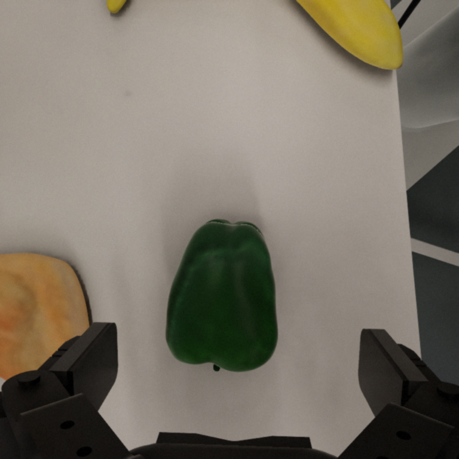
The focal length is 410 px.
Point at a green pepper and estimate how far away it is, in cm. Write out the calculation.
Position in the image: (217, 330)
Opposite edges: (221, 218), (221, 368)
Span in pixels = 368 - 218 = 150 px
Real span ~ 9.3 cm
Depth = focal length * real span / span in pixels = 410 * 9.3 / 150 = 25.4 cm
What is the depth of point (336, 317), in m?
0.305
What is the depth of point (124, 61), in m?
0.282
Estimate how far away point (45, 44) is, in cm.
28.3
